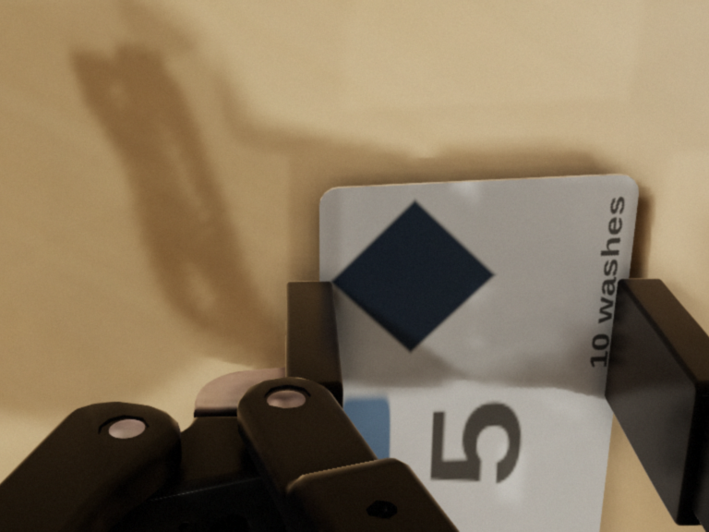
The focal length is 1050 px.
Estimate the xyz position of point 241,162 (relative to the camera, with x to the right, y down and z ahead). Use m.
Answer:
(-0.018, -0.017, 0.166)

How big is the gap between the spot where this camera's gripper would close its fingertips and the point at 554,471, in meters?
0.029

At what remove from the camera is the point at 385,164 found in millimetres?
168

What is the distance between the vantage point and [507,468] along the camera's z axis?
7.04 inches

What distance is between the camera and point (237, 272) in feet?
0.568

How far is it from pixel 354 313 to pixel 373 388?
0.045ft

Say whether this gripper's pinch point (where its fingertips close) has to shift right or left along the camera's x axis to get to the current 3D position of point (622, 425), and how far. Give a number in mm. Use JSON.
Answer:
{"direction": "right", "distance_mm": 23}

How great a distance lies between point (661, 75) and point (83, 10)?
89 millimetres

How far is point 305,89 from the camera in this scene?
16.3 cm

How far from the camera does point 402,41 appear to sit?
0.161 meters

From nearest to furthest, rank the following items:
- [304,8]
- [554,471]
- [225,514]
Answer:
[225,514] < [304,8] < [554,471]

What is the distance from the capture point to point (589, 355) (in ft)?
0.563

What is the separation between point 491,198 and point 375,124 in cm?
2.2

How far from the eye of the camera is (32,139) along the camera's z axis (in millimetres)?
163

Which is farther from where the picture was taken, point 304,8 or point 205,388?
point 304,8

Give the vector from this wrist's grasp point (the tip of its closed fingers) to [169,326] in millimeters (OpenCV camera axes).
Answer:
(-50, 0, 3)

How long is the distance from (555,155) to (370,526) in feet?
0.299

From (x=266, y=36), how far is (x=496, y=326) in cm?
5.8

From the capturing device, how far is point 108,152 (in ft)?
0.540

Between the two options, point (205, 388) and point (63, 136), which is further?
point (63, 136)

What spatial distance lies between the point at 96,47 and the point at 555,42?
7.0cm

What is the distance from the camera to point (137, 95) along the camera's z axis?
162 mm

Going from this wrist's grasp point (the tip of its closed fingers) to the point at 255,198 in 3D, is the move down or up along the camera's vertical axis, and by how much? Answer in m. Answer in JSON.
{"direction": "up", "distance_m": 0.022}

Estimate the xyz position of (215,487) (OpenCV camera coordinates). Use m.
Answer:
(-0.016, 0.025, 0.118)

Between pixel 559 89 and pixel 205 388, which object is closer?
pixel 205 388

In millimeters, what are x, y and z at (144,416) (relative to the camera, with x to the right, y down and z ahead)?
(-24, 17, 119)

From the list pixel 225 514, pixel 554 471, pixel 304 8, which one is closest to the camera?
pixel 225 514
